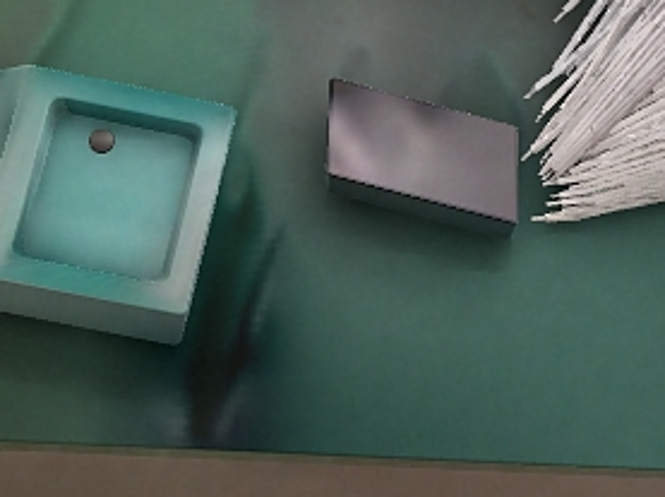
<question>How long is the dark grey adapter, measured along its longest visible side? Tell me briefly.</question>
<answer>Looks like 9.0 centimetres.</answer>
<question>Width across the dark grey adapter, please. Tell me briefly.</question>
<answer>Roughly 5.3 centimetres.</answer>
